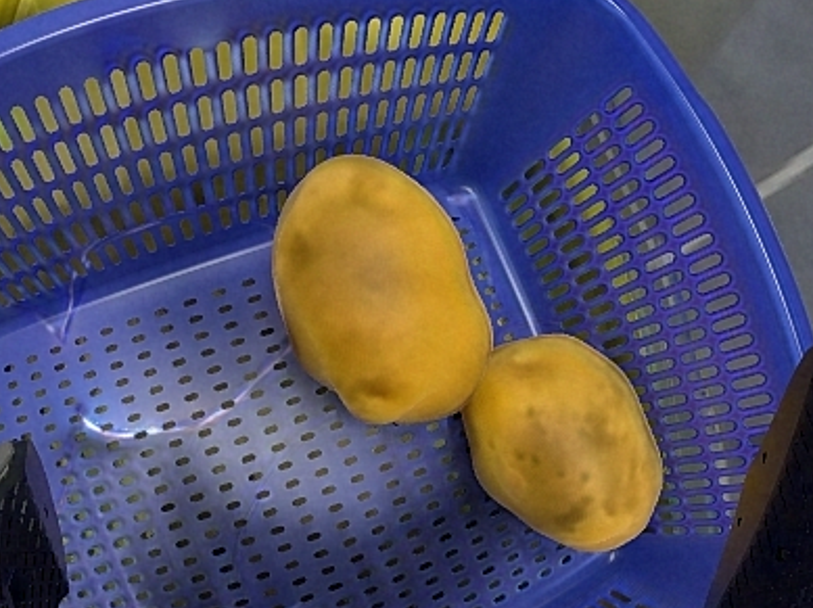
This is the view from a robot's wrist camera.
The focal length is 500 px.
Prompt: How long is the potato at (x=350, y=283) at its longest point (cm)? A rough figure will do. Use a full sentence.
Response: Measured end to end, the potato at (x=350, y=283) is approximately 9 cm.

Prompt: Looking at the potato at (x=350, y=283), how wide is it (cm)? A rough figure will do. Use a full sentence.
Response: Edge to edge, the potato at (x=350, y=283) spans 6 cm.

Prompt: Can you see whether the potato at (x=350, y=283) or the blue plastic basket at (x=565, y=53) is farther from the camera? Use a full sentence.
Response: As for the potato at (x=350, y=283) and the blue plastic basket at (x=565, y=53), the farther away is the blue plastic basket.

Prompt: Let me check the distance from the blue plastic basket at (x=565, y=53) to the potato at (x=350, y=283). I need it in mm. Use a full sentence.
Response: The Euclidean distance from the blue plastic basket at (x=565, y=53) to the potato at (x=350, y=283) measures 118 mm.

